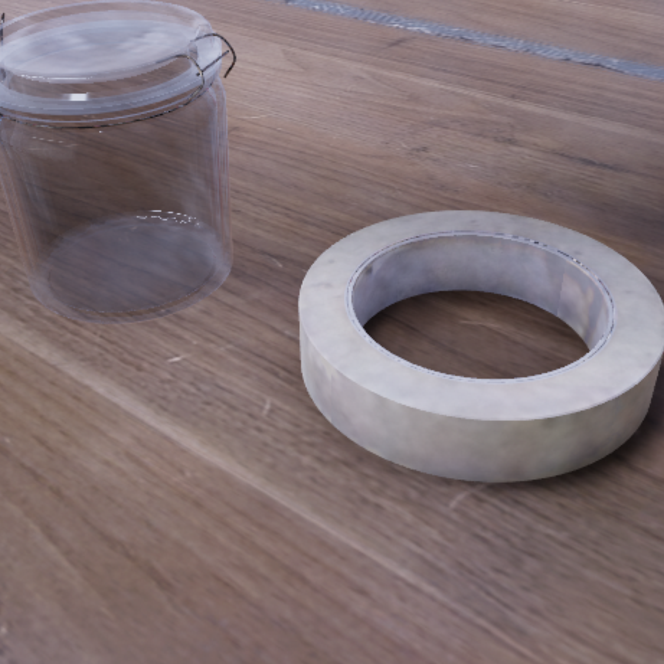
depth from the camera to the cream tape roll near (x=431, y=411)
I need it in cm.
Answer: 24.7
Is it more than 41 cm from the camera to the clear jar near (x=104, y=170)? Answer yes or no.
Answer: no
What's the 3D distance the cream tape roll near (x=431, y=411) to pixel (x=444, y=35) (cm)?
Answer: 37.4
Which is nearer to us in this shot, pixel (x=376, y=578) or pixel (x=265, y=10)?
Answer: pixel (x=376, y=578)
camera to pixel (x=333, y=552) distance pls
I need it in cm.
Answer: 24.0
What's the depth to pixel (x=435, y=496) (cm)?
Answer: 25.5
